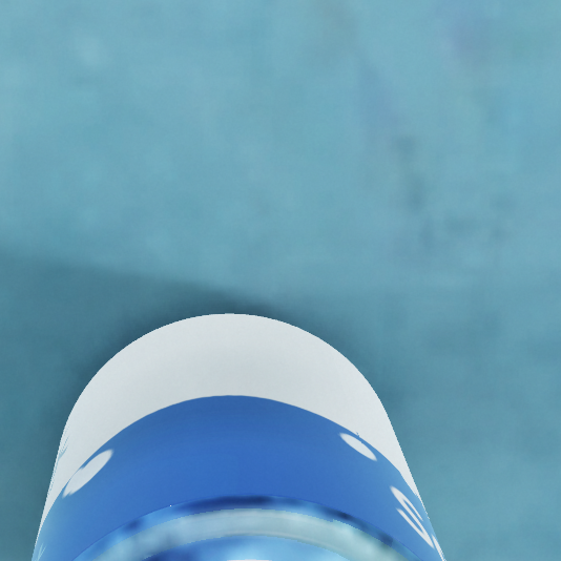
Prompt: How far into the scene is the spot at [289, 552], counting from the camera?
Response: approx. 0.187 metres

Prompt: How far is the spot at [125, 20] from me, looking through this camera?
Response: approx. 0.283 metres

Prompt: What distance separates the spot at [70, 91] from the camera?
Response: approx. 0.285 metres

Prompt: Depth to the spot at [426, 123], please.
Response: approx. 0.291 metres

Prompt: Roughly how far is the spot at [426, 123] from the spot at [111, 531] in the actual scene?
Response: approx. 0.127 metres

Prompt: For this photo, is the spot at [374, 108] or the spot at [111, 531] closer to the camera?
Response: the spot at [111, 531]

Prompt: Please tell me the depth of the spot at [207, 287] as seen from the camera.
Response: approx. 0.294 metres

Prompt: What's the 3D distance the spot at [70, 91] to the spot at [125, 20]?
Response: approx. 0.017 metres

